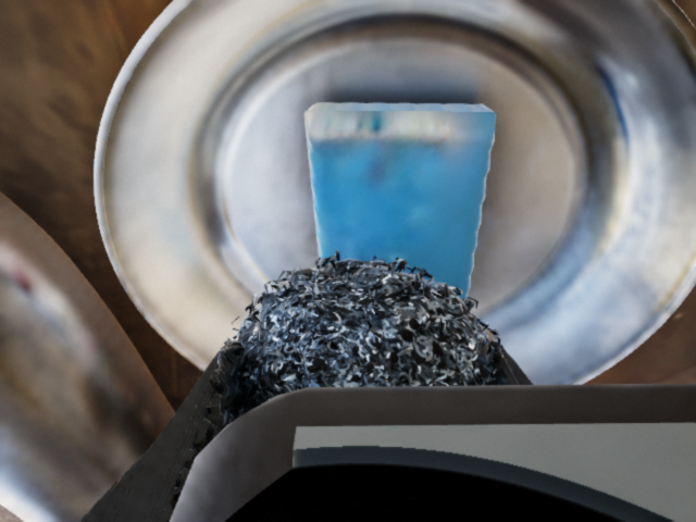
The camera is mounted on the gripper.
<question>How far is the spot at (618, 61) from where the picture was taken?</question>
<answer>The distance from the camera to the spot at (618, 61) comes out to 128 millimetres.</answer>
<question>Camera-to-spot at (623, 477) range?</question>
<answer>The spot at (623, 477) sits 15 millimetres from the camera.</answer>
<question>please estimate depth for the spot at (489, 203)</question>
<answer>The camera is separated from the spot at (489, 203) by 170 millimetres.</answer>
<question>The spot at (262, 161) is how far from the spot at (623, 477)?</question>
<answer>Taking depth into account, the spot at (623, 477) and the spot at (262, 161) are 157 millimetres apart.</answer>
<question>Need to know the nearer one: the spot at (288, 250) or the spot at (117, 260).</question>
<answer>When the spot at (288, 250) and the spot at (117, 260) are compared by distance to the camera, the closer is the spot at (117, 260).</answer>
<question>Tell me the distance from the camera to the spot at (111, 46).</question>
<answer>Along the camera's viewing axis, the spot at (111, 46) is 146 millimetres out.</answer>
